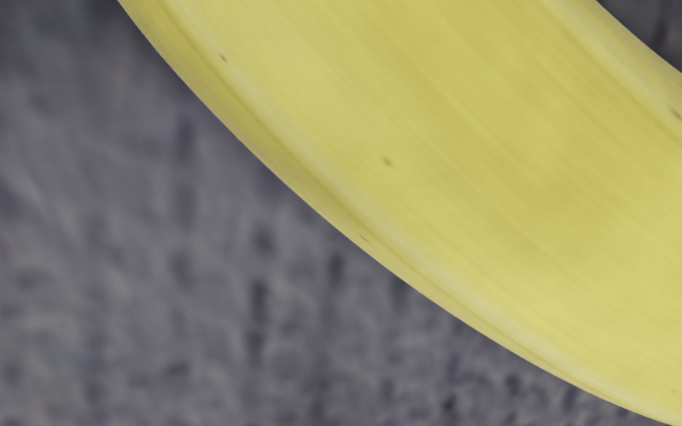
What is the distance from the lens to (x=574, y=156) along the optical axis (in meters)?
0.12

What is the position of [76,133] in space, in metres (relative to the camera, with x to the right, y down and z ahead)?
(-0.030, -0.009, 0.140)

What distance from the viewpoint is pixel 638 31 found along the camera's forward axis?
0.526 ft

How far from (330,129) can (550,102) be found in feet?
0.07

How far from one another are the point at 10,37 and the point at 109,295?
39 mm

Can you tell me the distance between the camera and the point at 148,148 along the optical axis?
0.14 m

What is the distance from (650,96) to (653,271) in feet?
0.06

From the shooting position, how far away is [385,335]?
179 mm

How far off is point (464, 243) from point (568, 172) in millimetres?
12

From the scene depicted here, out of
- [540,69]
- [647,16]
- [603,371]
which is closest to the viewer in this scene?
[540,69]

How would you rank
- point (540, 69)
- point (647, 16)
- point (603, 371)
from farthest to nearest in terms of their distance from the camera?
point (647, 16) → point (603, 371) → point (540, 69)

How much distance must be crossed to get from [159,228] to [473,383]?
2.50 inches

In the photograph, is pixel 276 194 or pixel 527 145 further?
pixel 276 194

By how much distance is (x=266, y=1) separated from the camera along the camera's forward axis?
0.334 ft

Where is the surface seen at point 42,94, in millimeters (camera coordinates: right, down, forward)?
(-33, -13, 135)

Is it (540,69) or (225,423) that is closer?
(540,69)

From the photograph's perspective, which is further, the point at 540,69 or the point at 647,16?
the point at 647,16

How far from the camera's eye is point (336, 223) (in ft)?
0.41

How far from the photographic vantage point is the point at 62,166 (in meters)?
0.14

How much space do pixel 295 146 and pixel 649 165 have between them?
37mm

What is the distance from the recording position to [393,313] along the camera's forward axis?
177 millimetres

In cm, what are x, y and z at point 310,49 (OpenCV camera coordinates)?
(-0.3, -1.4, 10.5)

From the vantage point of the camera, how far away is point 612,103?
12.0 cm
